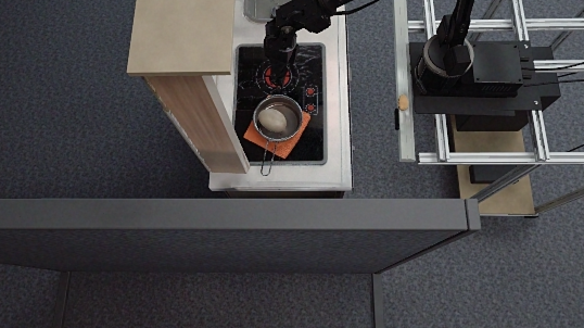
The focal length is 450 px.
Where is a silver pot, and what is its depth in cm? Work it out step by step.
Location: (293, 121)
Endpoints: (253, 120), (284, 142)
Apparent span = sqrt((284 - 253)^2 + (142 - 120)^2) = 38 px
Actual span ≈ 7.8 cm
Distance from the camera = focal length * actual span / apparent span = 450 * 7.8 / 38 = 92.4 cm
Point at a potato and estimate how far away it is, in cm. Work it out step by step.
Location: (278, 123)
Endpoints: (261, 111), (284, 128)
Apparent span = sqrt((284 - 261)^2 + (128 - 111)^2) = 29 px
Actual span ≈ 5.6 cm
Distance from the camera = focal length * actual span / apparent span = 450 * 5.6 / 29 = 86.9 cm
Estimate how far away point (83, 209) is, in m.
0.623
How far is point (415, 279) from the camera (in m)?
1.431
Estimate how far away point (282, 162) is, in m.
0.893
